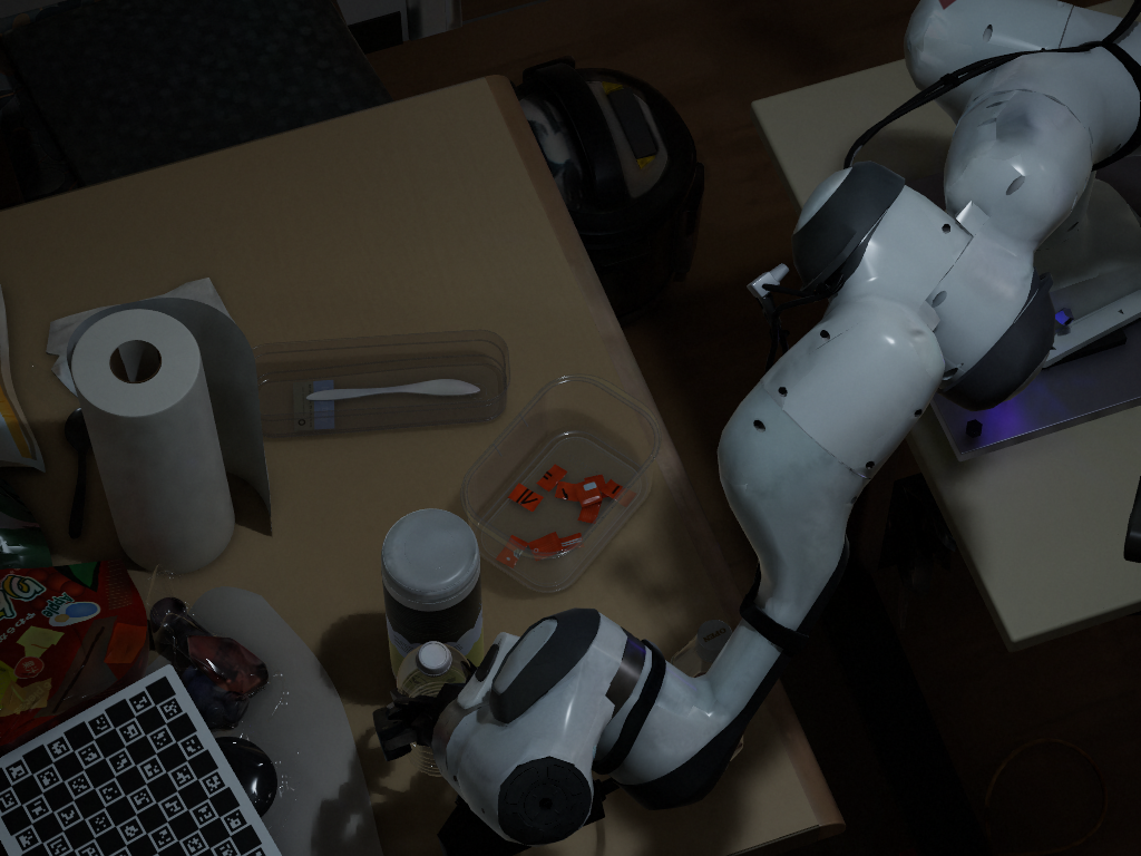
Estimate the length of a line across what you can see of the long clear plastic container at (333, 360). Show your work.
Actual size ≈ 9.1 cm
Opposite edges: (379, 335), (386, 430)
Size in the image = √((386 - 379)² + (430 - 335)²) = 95 px
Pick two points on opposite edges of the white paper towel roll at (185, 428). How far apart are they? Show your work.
Actual size ≈ 15.2 cm
Opposite edges: (94, 455), (259, 407)
Size in the image = √((259 - 94)² + (455 - 407)²) = 172 px
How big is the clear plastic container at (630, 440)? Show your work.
Actual size ≈ 20.2 cm
Opposite edges: (490, 562), (632, 395)
Size in the image = √((632 - 490)² + (562 - 395)²) = 219 px
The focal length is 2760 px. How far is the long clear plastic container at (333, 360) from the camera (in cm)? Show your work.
Distance from the camera = focal length × actual size / size in the image = 2760 × 9.1 / 95 = 264.4 cm
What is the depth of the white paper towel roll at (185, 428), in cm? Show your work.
Distance from the camera = focal length × actual size / size in the image = 2760 × 15.2 / 172 = 243.9 cm
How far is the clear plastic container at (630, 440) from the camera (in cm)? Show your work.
Distance from the camera = focal length × actual size / size in the image = 2760 × 20.2 / 219 = 254.6 cm
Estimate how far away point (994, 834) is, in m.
3.233
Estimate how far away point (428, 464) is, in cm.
261.0
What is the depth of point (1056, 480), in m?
2.523
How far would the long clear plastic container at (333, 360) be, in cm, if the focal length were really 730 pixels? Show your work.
Distance from the camera = focal length × actual size / size in the image = 730 × 9.1 / 95 = 69.9 cm
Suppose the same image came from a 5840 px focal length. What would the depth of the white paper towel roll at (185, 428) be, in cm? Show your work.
Distance from the camera = focal length × actual size / size in the image = 5840 × 15.2 / 172 = 516.1 cm
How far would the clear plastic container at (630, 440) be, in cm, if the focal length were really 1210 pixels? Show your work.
Distance from the camera = focal length × actual size / size in the image = 1210 × 20.2 / 219 = 111.6 cm
